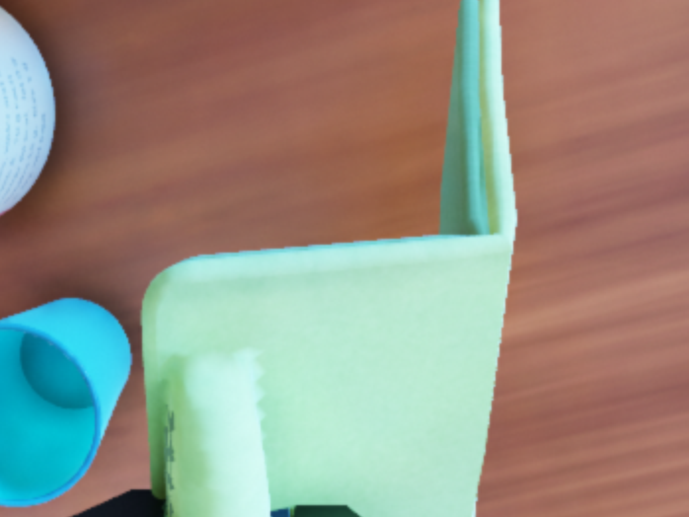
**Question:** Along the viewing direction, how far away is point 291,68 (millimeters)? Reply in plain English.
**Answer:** In camera coordinates, point 291,68 has a depth of 317 millimetres.

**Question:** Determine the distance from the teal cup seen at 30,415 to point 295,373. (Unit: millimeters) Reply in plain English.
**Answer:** The 3D distance between the teal cup seen at 30,415 and point 295,373 comes to 206 millimetres.

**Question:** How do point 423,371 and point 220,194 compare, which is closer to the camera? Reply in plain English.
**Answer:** Comparing how far point 423,371 and point 220,194 are from the camera, the nearer is point 423,371.

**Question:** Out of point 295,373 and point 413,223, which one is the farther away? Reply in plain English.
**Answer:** Seen from the camera, of point 295,373 and point 413,223 the further one is point 413,223.

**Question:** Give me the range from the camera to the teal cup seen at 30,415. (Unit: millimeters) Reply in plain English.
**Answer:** The scene depth at the teal cup seen at 30,415 is 323 millimetres.

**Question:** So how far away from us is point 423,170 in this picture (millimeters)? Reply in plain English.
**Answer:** The scene depth at point 423,170 is 319 millimetres.

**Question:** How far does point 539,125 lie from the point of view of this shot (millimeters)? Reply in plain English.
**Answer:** Point 539,125 has a depth from the camera of 315 millimetres.

